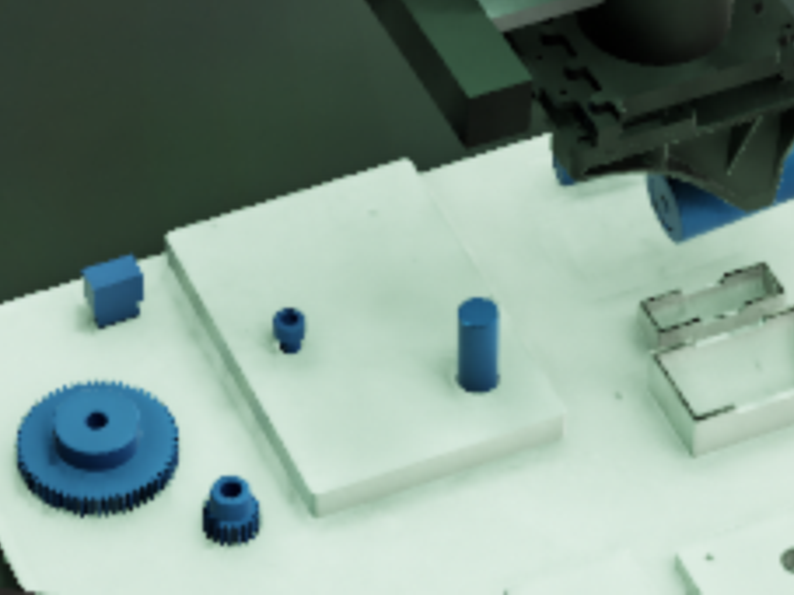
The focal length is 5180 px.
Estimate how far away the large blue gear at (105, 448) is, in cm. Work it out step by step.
Actual size ≈ 6.1 cm
Edges: (18, 448), (178, 448)
Size in the image = 178 − 18 = 160 px
Depth = focal length × actual size / size in the image = 5180 × 6.1 / 160 = 197.5 cm
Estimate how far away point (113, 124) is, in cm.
211.5
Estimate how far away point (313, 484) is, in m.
1.941
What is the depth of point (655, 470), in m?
1.959
